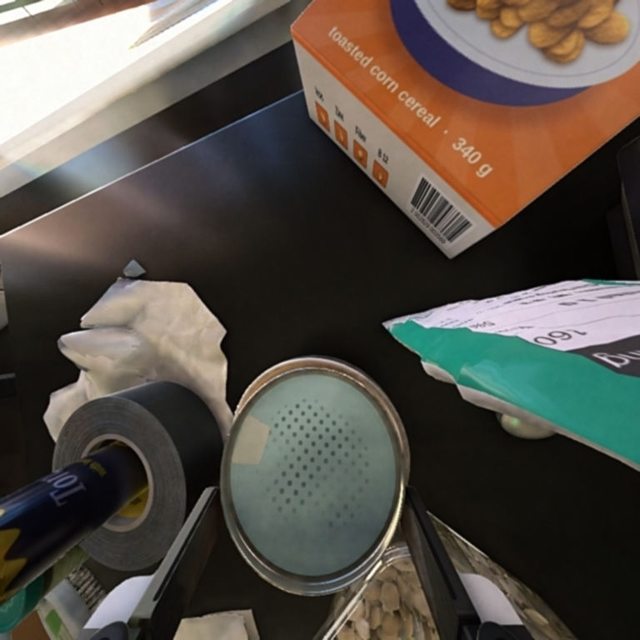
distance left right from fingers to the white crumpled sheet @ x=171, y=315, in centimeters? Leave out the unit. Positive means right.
-17.0
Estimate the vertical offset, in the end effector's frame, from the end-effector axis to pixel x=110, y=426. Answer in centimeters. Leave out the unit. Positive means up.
-1.9
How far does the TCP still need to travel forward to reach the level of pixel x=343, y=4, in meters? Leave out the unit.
0.061
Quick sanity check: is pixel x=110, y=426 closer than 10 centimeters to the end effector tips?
No.
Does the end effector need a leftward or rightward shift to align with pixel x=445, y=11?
right
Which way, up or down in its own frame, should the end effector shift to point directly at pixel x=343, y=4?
up
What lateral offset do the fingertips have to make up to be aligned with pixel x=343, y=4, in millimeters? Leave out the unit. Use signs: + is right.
21
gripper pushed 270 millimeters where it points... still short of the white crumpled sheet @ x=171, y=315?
No.
